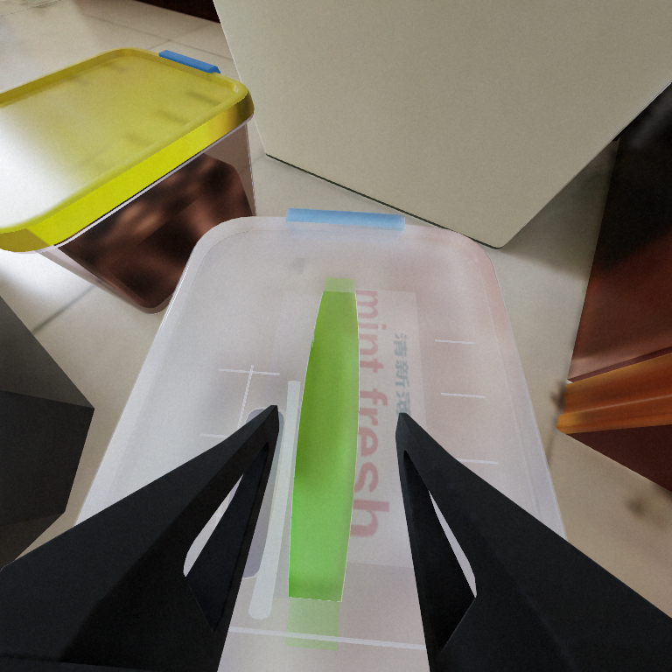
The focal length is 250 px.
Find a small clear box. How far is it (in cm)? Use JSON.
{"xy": [325, 216], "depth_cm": 17.1}
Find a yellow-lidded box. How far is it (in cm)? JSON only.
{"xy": [164, 213], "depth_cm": 25.4}
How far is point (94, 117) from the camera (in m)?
0.241
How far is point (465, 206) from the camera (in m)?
0.360
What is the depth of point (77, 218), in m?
0.187
